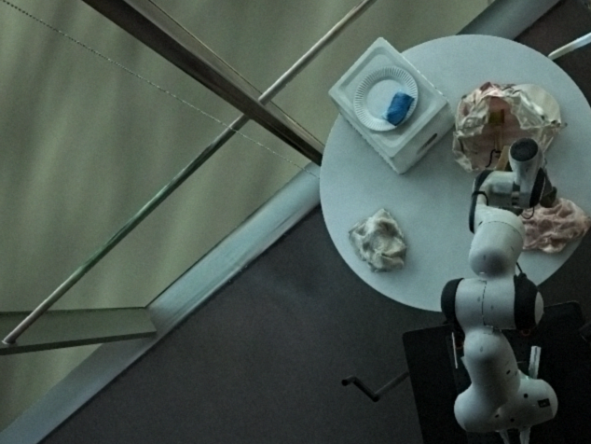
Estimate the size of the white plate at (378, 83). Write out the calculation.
Real size ≈ 22.3 cm
Edges: (385, 66), (385, 130)
Size in pixels = 130 − 66 = 64 px
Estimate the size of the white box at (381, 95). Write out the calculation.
Real size ≈ 39.8 cm
Edges: (352, 66), (432, 146)
Size in pixels = √((432 − 352)² + (146 − 66)²) = 113 px
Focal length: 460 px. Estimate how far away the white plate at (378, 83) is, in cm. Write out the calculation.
Distance from the camera = focal length × real size / size in pixels = 460 × 22.3 / 64 = 160.3 cm
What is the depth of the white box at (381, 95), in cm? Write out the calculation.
Distance from the camera = focal length × real size / size in pixels = 460 × 39.8 / 113 = 162.0 cm
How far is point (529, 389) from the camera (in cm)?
112.8
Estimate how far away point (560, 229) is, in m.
1.465
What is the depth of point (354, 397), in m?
2.469
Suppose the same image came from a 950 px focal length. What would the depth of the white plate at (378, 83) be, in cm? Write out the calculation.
Distance from the camera = focal length × real size / size in pixels = 950 × 22.3 / 64 = 331.0 cm
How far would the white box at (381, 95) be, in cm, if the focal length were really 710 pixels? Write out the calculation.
Distance from the camera = focal length × real size / size in pixels = 710 × 39.8 / 113 = 250.1 cm
